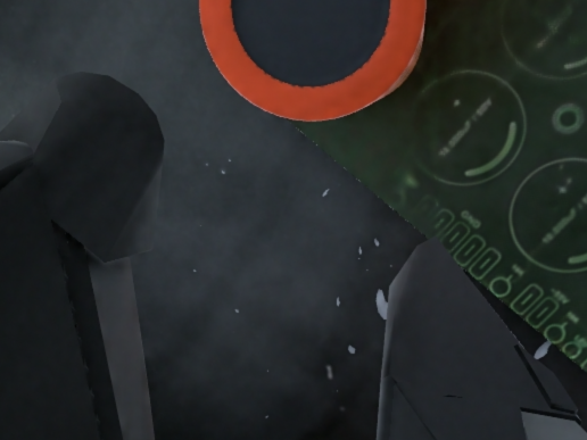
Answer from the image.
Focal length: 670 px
Query: how far past the point at (461, 281) is the point at (278, 310), depth-wise
Result: about 12.6 cm
Query: So how far away from us is the point at (362, 434) in this picture?
Result: about 19.5 cm
Query: The point at (332, 301) or the point at (412, 276): which one is farther away from the camera?
Result: the point at (332, 301)
Query: Depth comparison between the point at (193, 52) and the point at (134, 324): which is farther?
Result: the point at (193, 52)
Query: The point at (412, 276) is how far from the point at (461, 281)?
Result: about 0.5 cm
